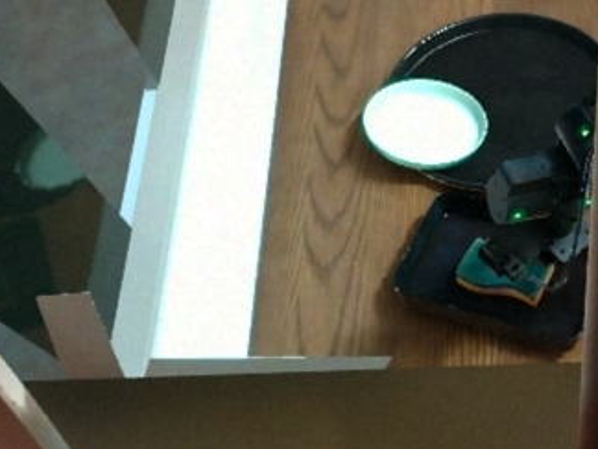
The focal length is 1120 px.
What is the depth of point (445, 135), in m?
1.698
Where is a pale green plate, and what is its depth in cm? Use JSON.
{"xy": [443, 117], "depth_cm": 172.3}
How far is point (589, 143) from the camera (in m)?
1.204
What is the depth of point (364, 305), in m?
1.573
